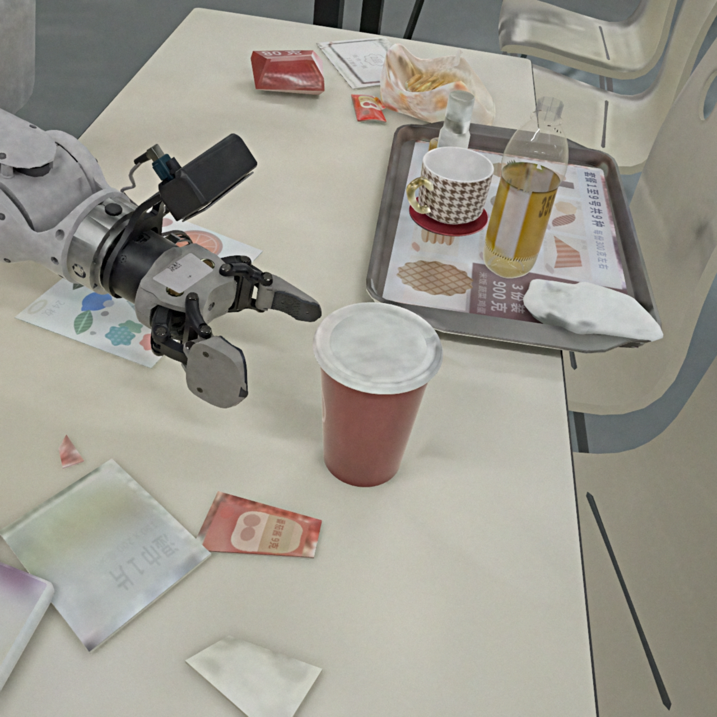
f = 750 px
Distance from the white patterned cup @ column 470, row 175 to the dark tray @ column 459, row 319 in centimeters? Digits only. 24
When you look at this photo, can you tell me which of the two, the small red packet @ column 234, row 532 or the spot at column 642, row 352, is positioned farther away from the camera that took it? spot at column 642, row 352
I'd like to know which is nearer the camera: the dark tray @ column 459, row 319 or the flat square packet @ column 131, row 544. flat square packet
